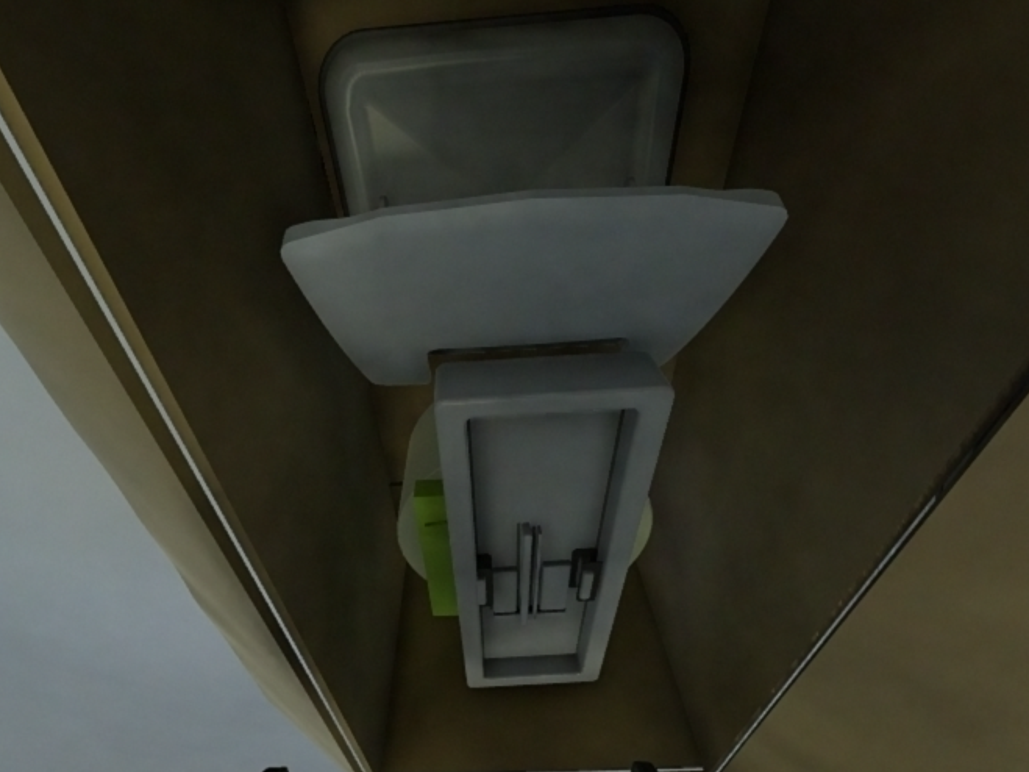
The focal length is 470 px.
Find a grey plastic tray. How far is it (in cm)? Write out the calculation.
Position in the image: (567, 439)
Endpoints: (448, 525), (641, 514)
Apparent size = sqrt((641 - 448)^2 + (525 - 514)^2) = 193 px
Real size ≈ 5.7 cm
Distance = focal length * real size / apparent size = 470 * 5.7 / 193 = 13.9 cm
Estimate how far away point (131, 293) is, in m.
0.066
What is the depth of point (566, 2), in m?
0.124
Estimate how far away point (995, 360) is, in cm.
7.3
